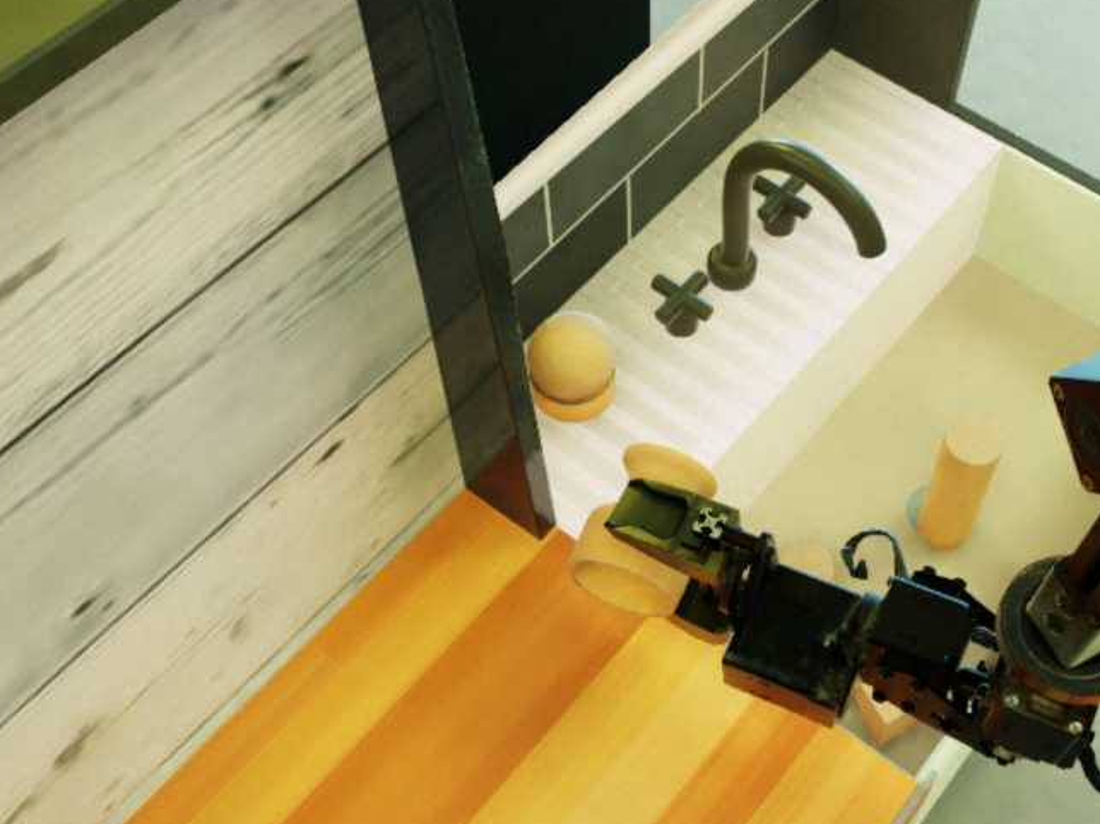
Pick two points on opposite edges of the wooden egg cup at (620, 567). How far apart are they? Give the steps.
Real span ≈ 4.9 cm
Endpoints: (583, 528), (667, 616)
Apparent span = √((667 - 583)² + (616 - 528)²) = 122 px
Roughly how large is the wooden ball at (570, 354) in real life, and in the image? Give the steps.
Real span ≈ 4.1 cm
Endpoints: (539, 386), (602, 323)
Apparent span = √((602 - 539)² + (386 - 323)²) = 89 px
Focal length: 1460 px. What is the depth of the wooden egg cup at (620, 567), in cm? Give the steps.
Distance from the camera = focal length · real span / apparent span = 1460 · 4.9 / 122 = 58.6 cm
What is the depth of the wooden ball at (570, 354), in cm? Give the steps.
Distance from the camera = focal length · real span / apparent span = 1460 · 4.1 / 89 = 67.3 cm
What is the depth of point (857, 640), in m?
0.549
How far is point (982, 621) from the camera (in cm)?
55.5
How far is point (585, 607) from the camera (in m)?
0.653
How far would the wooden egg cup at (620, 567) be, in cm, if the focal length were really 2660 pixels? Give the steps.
Distance from the camera = focal length · real span / apparent span = 2660 · 4.9 / 122 = 106.8 cm
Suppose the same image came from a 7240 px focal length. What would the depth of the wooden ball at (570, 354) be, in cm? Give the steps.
Distance from the camera = focal length · real span / apparent span = 7240 · 4.1 / 89 = 333.5 cm
